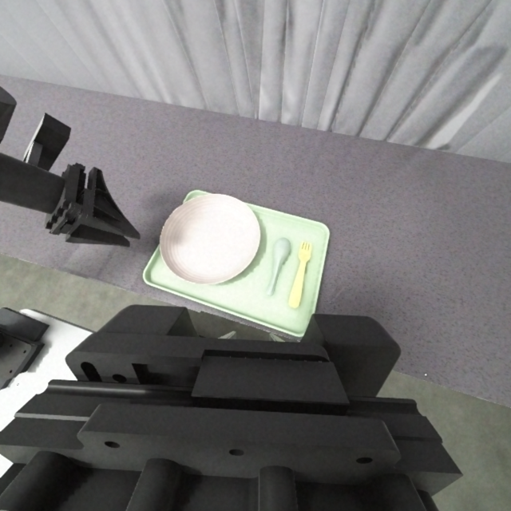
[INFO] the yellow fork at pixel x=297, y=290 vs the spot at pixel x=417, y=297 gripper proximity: The yellow fork.
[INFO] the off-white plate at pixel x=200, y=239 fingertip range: 11.4in.
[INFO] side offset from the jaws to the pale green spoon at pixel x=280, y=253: 2.0in right.
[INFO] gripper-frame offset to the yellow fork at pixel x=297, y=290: 3.3in right, then 2.8in down, then 6.9in forward.
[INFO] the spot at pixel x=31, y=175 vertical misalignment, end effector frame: 5.5in up.
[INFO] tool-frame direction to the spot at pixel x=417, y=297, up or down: Down.
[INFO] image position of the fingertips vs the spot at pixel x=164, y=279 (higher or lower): Lower.
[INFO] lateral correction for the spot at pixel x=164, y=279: Left.
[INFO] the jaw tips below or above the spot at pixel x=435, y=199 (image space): Below.
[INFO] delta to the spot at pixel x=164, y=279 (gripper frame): 8.0in left, then 2.5in down, then 7.5in forward.
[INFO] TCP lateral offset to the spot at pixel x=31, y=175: 11.0in left.
